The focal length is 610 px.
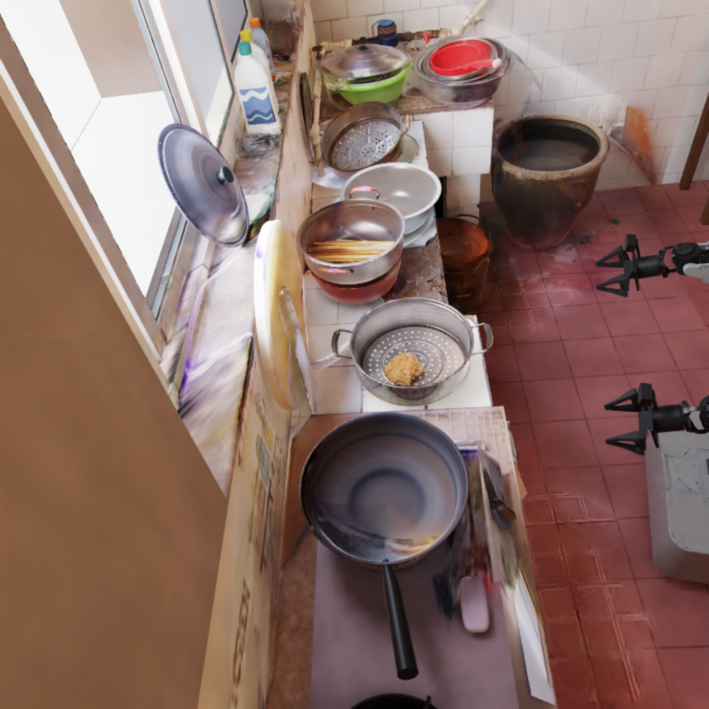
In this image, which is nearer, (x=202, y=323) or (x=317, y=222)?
(x=202, y=323)

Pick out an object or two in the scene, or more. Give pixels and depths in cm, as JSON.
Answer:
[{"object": "steel perforated steamer", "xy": [440, 320], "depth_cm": 159.6}, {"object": "large dark water basin", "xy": [544, 161], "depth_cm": 276.1}, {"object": "pan lid", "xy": [185, 173], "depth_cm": 120.3}, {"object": "steel pot", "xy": [357, 213], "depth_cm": 176.0}, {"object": "white plastic bottle", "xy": [257, 88], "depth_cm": 156.7}, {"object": "black wok", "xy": [414, 496], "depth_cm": 113.9}]

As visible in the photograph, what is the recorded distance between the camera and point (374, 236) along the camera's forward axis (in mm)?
1757

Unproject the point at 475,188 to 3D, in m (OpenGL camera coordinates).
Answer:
(0.514, 0.702, -2.588)

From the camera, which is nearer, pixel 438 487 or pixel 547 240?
pixel 438 487

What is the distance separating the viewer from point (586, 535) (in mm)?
1987

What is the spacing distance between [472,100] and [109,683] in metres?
2.191

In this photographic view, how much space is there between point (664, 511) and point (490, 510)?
3.058ft

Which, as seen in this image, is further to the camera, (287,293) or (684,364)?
(684,364)

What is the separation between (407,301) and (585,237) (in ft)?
5.703

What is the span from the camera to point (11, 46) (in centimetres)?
72.2

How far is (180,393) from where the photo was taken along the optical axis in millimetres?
1086

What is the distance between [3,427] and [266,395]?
0.810 meters

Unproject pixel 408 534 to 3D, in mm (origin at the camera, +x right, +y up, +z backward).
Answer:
(96, -320, -1085)

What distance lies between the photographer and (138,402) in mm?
661

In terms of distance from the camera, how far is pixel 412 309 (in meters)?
1.602

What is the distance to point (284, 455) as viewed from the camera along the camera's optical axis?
1379 mm

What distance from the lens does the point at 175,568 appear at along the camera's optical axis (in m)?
0.728
